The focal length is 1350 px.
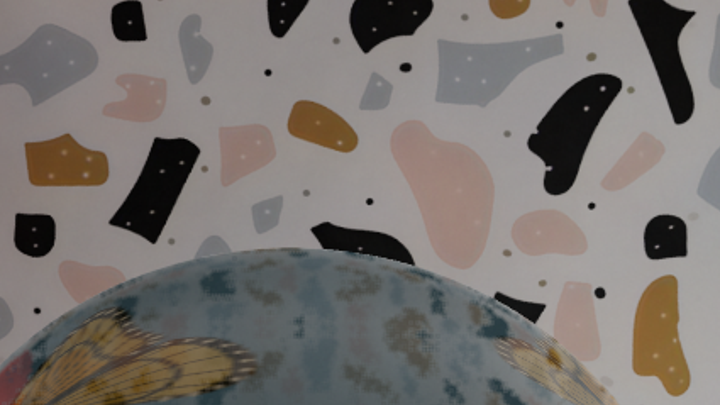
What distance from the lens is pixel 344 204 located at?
2.142ft

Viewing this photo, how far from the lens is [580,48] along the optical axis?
642 millimetres

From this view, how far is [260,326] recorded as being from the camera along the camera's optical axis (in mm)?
107

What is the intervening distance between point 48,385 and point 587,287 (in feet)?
1.87

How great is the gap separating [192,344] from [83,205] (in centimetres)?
56.1

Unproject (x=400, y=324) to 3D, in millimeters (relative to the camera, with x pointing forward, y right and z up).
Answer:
(111, 3, -10)

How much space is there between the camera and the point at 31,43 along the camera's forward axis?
63.9 centimetres

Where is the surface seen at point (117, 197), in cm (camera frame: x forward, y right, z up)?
(65.1, -11.8, 0.3)

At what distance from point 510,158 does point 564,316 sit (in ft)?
0.27

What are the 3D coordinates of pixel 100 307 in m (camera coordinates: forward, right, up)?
(0.125, -0.024, -0.010)

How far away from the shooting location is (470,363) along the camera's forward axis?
105 millimetres

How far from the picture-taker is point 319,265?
0.413ft

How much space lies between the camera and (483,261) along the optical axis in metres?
0.66

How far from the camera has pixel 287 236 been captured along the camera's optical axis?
0.66 meters

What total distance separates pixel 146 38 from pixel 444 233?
171 mm

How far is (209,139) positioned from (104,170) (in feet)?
0.18

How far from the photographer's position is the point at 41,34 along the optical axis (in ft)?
2.10
